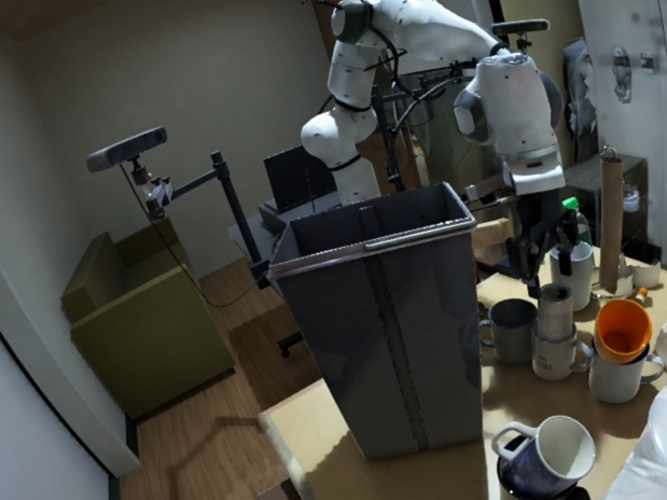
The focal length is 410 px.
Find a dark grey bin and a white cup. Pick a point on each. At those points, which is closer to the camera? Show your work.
Dark grey bin: pixel (377, 311), depth: about 45.0 cm
White cup: pixel (563, 359), depth: about 60.0 cm
Compare the depths: 45.0 < 60.0
Answer: dark grey bin
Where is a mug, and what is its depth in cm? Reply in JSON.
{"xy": [612, 388], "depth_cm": 53.2}
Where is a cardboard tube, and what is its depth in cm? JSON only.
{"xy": [609, 265], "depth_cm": 74.6}
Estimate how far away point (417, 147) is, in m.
2.255
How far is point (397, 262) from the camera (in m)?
0.417
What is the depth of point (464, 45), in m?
0.603
